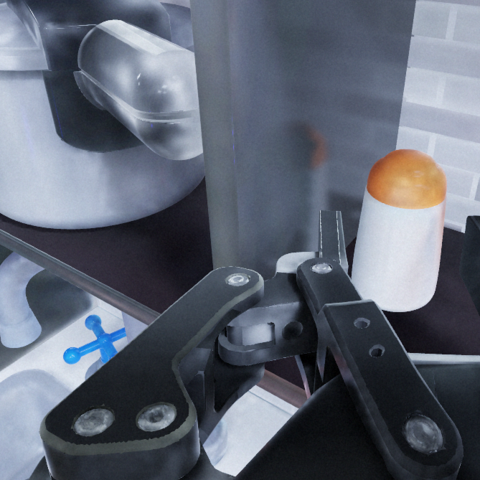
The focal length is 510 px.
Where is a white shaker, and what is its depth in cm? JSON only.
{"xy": [387, 276], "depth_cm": 19.1}
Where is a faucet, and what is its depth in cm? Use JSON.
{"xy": [14, 325], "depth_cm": 31.8}
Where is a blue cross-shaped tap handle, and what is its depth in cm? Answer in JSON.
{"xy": [71, 357], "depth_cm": 37.2}
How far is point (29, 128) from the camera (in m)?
0.211
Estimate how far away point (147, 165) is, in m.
0.236
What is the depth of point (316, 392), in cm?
9.2
